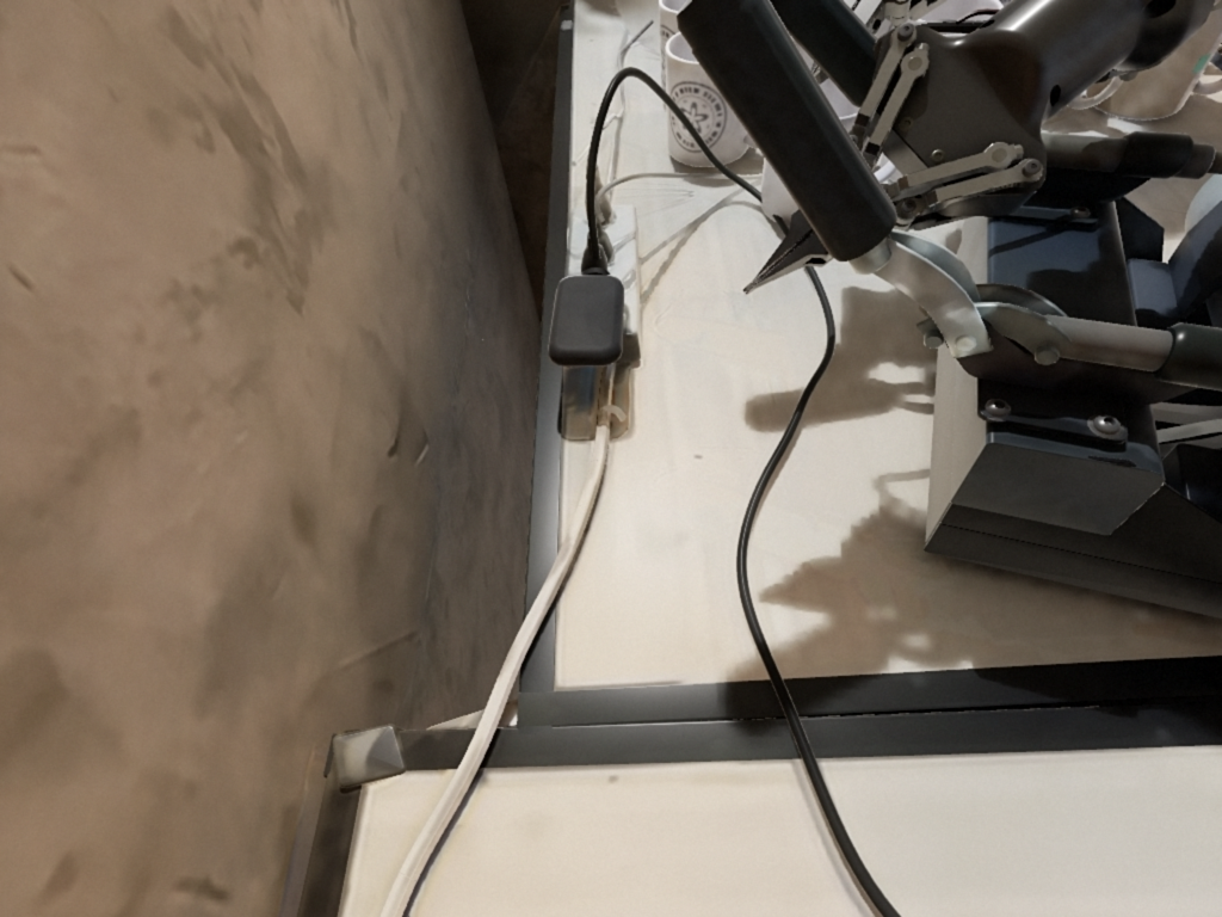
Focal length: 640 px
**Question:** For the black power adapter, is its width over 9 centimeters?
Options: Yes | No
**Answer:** No

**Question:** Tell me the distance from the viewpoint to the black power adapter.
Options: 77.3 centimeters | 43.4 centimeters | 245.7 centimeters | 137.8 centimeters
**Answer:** 43.4 centimeters

